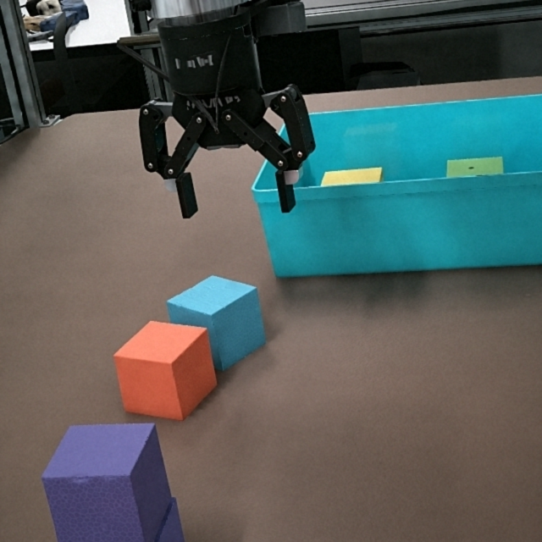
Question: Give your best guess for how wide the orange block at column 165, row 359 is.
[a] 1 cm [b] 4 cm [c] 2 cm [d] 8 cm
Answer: d

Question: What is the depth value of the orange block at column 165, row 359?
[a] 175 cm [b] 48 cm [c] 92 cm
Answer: c

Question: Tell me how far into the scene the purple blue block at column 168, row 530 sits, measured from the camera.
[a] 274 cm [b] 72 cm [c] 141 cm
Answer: b

